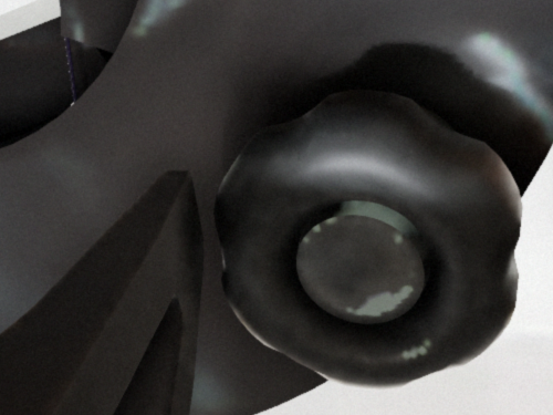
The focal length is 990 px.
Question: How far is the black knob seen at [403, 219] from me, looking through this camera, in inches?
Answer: 4.2

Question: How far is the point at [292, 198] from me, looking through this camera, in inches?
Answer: 4.1

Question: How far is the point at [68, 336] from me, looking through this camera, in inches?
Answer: 3.3

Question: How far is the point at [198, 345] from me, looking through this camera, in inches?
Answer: 6.1

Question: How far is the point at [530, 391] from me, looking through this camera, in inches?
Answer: 17.3

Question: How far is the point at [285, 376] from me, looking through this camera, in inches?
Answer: 6.0

